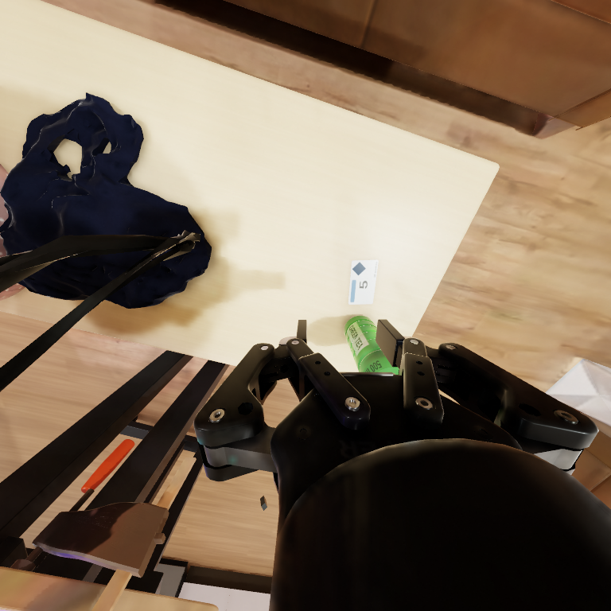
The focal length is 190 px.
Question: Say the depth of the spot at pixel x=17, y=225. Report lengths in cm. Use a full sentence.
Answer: The depth of the spot at pixel x=17, y=225 is 27.4 centimeters.

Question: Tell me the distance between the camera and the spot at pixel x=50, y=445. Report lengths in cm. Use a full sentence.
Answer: Relative to the camera, the spot at pixel x=50, y=445 sits at a depth of 35.8 centimeters.

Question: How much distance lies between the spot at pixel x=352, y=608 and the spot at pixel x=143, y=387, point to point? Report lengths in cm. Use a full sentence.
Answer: The segment joining the spot at pixel x=352, y=608 and the spot at pixel x=143, y=387 has a length of 68.0 centimeters.

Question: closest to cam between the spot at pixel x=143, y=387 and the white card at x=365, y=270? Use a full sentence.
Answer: The nearer to the camera, of the spot at pixel x=143, y=387 and the white card at x=365, y=270, is the white card at x=365, y=270.

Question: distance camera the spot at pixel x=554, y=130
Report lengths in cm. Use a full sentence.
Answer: Looking through the camera, the spot at pixel x=554, y=130 is about 60.3 centimeters away.

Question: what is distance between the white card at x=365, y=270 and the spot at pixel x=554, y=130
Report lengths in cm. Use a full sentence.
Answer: The white card at x=365, y=270 and the spot at pixel x=554, y=130 sit about 86.1 centimeters from each other.

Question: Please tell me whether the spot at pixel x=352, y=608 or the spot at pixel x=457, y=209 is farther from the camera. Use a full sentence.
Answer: Depth comparison of the spot at pixel x=352, y=608 and the spot at pixel x=457, y=209: the farther is the spot at pixel x=457, y=209.

